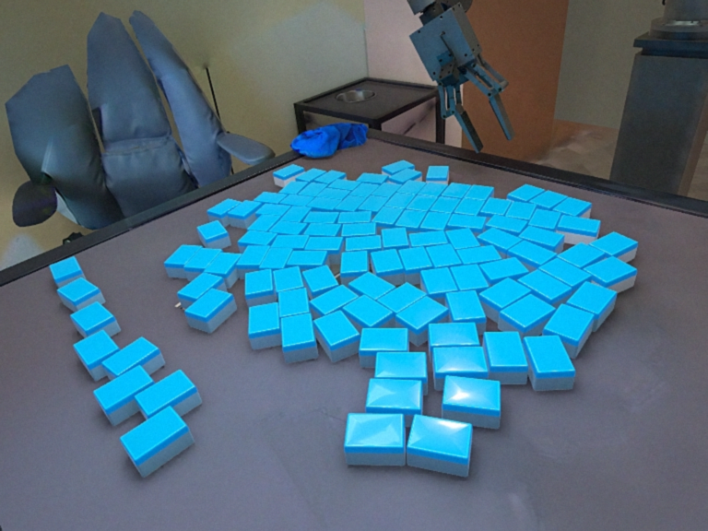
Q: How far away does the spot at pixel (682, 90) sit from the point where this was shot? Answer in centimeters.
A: Roughly 93.3 centimeters
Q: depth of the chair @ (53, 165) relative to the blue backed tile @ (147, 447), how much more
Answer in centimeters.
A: Roughly 91.0 centimeters
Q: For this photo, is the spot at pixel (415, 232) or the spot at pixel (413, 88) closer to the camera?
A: The spot at pixel (415, 232)
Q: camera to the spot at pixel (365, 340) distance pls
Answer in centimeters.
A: Roughly 51.5 centimeters
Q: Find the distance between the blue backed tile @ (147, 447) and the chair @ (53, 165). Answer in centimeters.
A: Roughly 119.9 centimeters
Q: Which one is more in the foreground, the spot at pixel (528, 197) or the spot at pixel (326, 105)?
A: The spot at pixel (528, 197)
